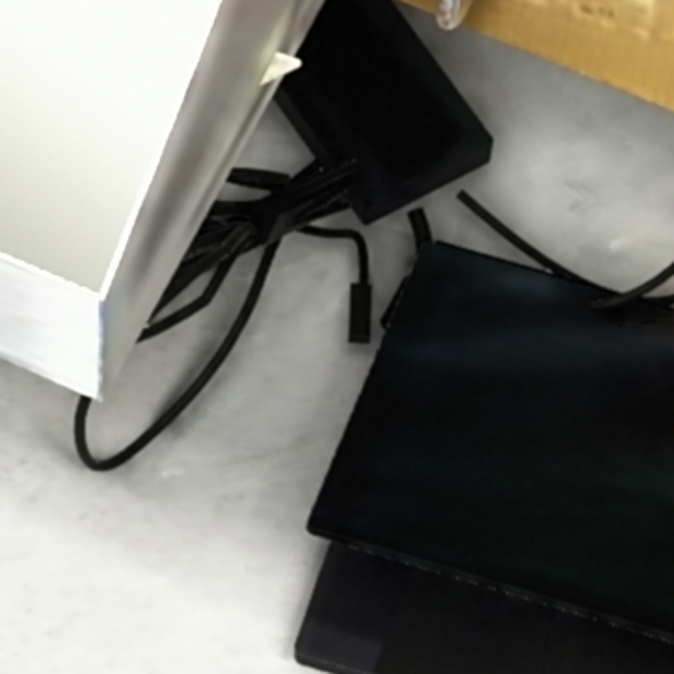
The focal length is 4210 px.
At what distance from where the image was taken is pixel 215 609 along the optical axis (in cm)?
201.6

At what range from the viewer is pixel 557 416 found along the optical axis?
6.587ft

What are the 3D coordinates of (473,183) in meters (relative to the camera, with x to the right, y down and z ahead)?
(0.070, -0.078, 2.141)

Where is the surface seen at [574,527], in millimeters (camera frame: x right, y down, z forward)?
(110, 88, 1947)

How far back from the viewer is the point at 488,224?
2.119 m

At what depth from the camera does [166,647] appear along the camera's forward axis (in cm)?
200.5

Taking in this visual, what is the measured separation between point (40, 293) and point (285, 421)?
689 millimetres

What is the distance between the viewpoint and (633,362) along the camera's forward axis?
204.9cm

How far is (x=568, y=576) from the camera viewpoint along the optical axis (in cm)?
192.1

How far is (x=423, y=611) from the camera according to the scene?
2.008 metres

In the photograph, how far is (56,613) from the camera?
2.010 meters

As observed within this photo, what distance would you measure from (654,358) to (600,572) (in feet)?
0.539

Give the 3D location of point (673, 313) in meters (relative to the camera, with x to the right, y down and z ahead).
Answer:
(0.166, -0.012, 2.084)

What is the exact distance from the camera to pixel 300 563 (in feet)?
6.662
